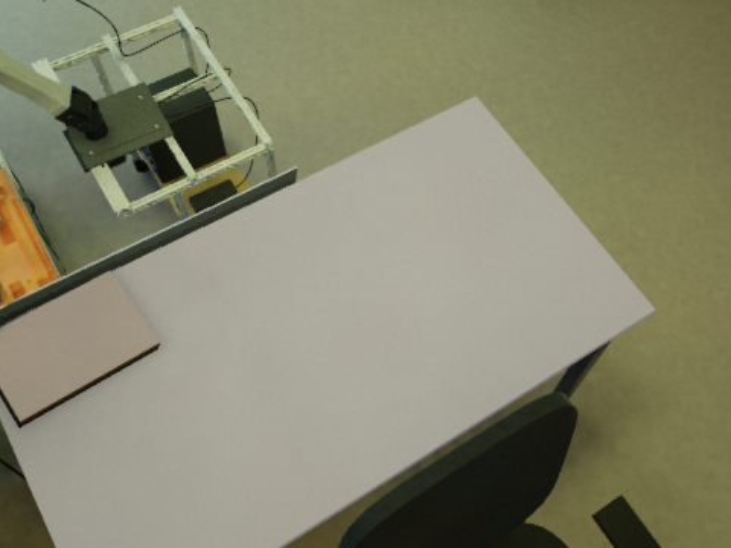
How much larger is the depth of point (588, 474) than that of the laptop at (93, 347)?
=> Point (588, 474) sits 0.60m further back.
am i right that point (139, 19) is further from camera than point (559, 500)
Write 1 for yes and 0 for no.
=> 1
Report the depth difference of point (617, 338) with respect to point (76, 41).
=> -0.53m, approximately.
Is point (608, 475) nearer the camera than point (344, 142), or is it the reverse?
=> It looks like point (608, 475) is nearer.
